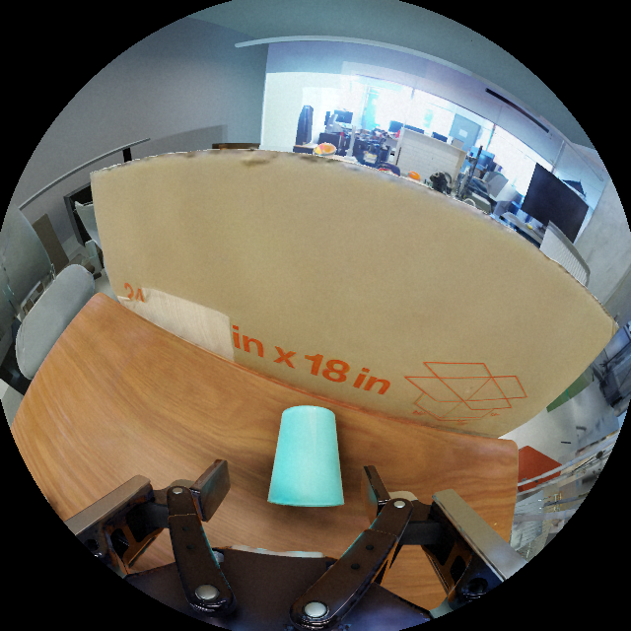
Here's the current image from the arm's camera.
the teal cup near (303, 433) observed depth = 126 mm
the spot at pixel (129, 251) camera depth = 181 mm
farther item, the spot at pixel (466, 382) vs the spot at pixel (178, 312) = the spot at pixel (178, 312)
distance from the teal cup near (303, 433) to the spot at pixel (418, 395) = 127 mm
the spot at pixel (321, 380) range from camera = 215 mm
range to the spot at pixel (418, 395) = 193 mm
